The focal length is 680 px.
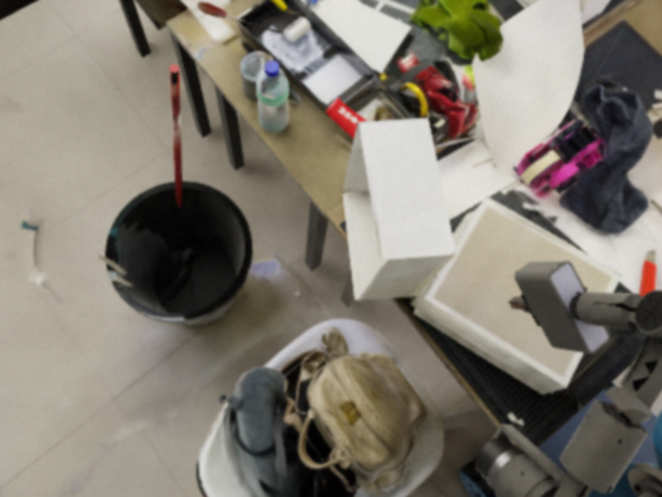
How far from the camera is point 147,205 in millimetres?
1942

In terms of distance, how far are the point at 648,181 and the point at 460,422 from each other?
2.576 ft

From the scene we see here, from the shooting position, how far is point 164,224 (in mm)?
2082

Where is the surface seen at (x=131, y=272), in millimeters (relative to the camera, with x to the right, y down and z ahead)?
(-590, 71, 1990)

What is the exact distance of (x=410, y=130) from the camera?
1199mm

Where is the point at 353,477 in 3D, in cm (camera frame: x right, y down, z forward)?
(5.0, 51.1, 154.3)

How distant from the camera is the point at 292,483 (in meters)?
1.492

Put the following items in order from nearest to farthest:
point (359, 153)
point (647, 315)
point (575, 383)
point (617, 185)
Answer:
point (647, 315) → point (359, 153) → point (575, 383) → point (617, 185)

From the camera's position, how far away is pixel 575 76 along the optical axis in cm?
155.3

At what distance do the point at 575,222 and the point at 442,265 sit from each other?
1.527 ft

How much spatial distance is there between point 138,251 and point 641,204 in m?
1.383

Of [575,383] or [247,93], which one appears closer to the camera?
[575,383]

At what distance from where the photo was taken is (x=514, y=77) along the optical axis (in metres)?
1.599

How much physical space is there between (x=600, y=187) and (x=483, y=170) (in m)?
0.253

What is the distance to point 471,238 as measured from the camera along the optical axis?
136.6 cm

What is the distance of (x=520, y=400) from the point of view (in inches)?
54.48

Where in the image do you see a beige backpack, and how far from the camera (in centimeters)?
(353, 405), 144.3 centimeters
